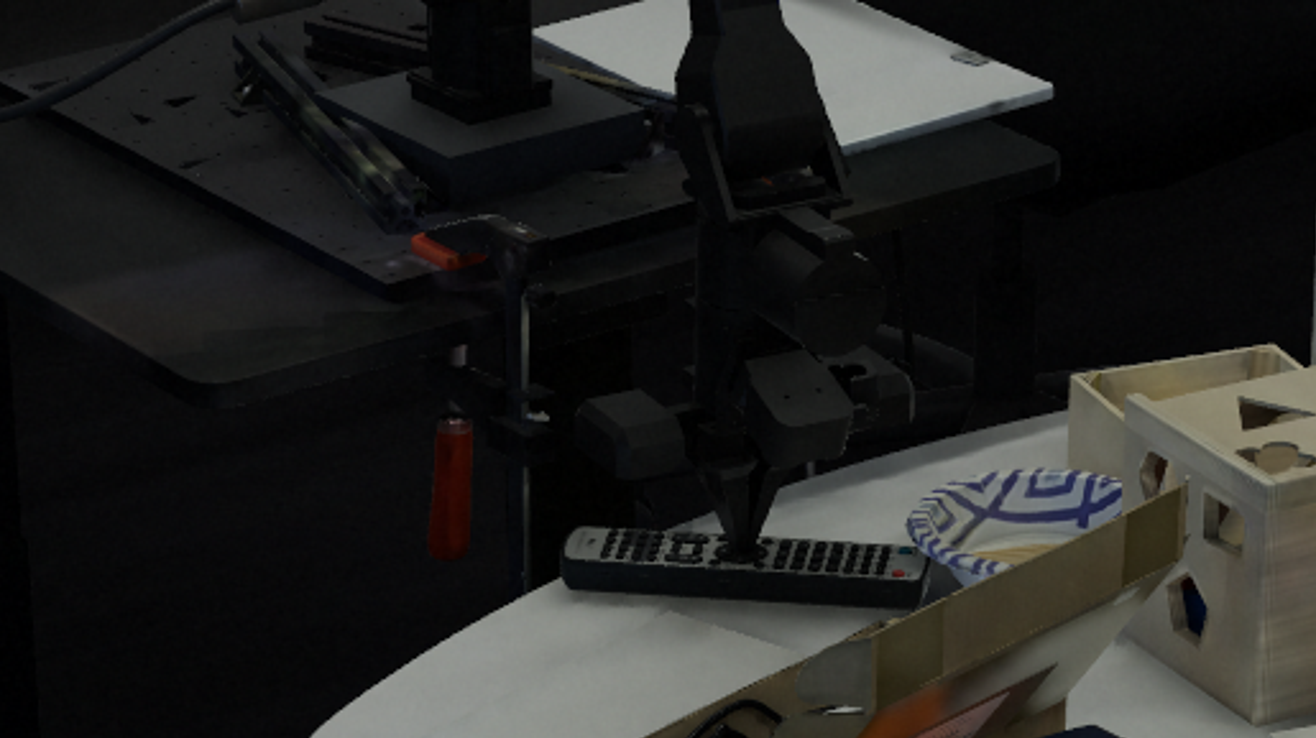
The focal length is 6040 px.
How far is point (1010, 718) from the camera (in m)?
3.110
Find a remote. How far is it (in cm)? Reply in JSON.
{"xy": [665, 570], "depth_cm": 335.3}
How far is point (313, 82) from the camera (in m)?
3.619
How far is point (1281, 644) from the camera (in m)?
3.191
